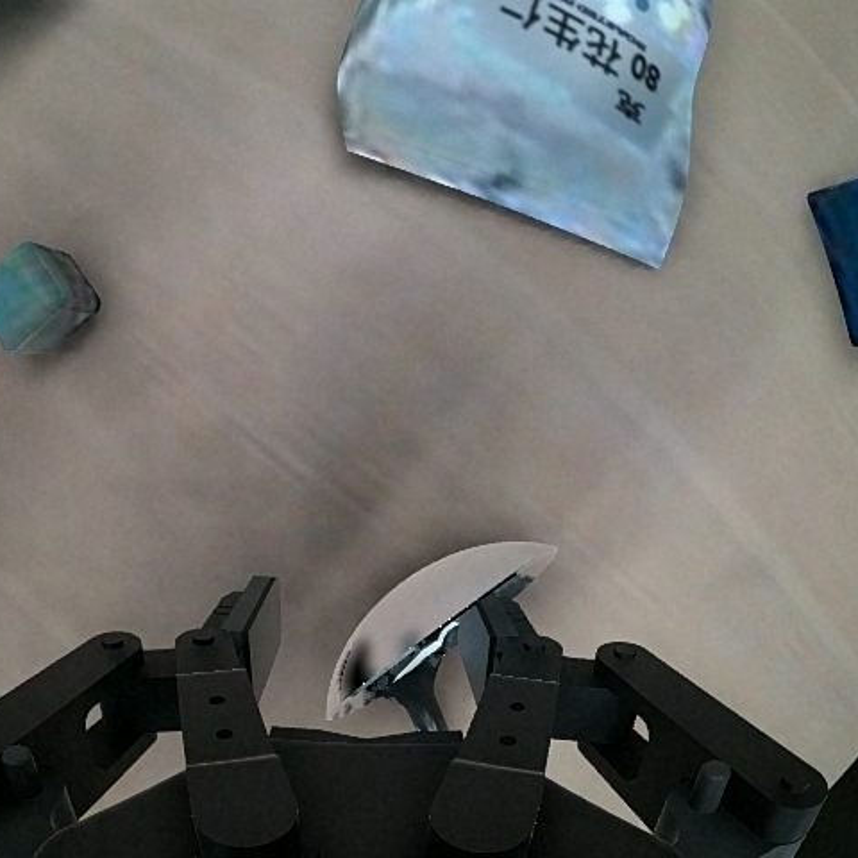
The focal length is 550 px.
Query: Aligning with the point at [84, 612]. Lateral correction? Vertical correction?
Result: left by 9.9 cm; down by 1.4 cm
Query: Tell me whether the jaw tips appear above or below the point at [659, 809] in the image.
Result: above
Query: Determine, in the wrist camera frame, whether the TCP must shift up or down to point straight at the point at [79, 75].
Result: up
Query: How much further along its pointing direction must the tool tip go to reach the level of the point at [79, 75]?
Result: 1.4 cm
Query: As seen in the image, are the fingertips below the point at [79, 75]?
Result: yes
